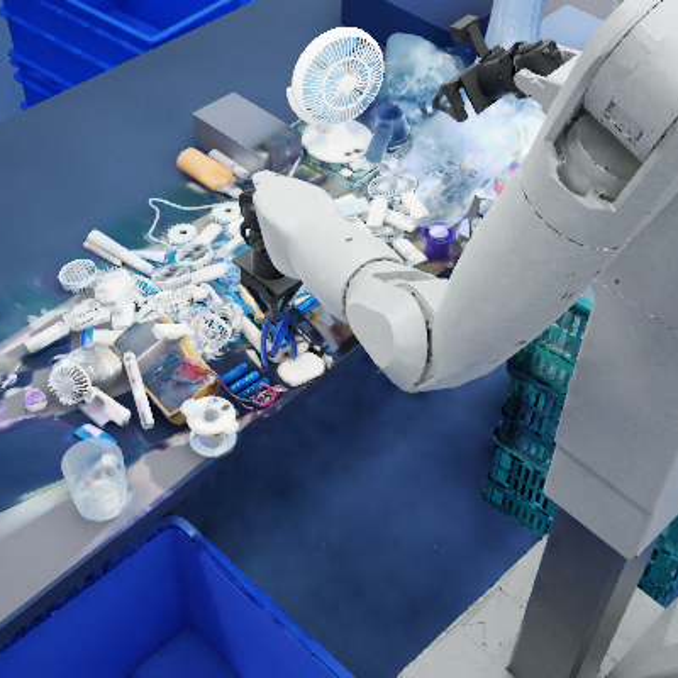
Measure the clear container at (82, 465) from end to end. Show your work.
Real span ≈ 11.3 cm
Opposite edges: (86, 439), (106, 520)
Span in pixels = √((106 − 86)² + (520 − 439)²) = 83 px
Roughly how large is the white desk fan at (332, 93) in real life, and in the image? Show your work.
Real span ≈ 25.2 cm
Opposite edges: (320, 160), (345, 27)
Span in pixels = √((345 − 320)² + (160 − 27)²) = 135 px
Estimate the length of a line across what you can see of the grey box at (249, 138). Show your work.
Real span ≈ 20.7 cm
Opposite edges: (200, 109), (293, 165)
Span in pixels = √((293 − 200)² + (165 − 109)²) = 109 px
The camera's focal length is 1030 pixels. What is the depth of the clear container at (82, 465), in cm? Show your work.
Depth = focal length × real span / span in pixels = 1030 × 11.3 / 83 = 140.2 cm
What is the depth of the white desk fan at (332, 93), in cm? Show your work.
Depth = focal length × real span / span in pixels = 1030 × 25.2 / 135 = 192.3 cm
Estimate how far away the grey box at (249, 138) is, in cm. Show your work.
Depth = focal length × real span / span in pixels = 1030 × 20.7 / 109 = 195.6 cm
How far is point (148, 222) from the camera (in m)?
1.832
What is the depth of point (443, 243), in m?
1.774
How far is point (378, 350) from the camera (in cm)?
108.6
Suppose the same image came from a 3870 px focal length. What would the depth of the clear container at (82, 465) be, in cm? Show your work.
Depth = focal length × real span / span in pixels = 3870 × 11.3 / 83 = 526.9 cm
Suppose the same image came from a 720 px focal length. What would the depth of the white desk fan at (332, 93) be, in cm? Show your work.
Depth = focal length × real span / span in pixels = 720 × 25.2 / 135 = 134.4 cm
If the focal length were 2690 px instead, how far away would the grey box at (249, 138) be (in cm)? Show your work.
Depth = focal length × real span / span in pixels = 2690 × 20.7 / 109 = 510.9 cm
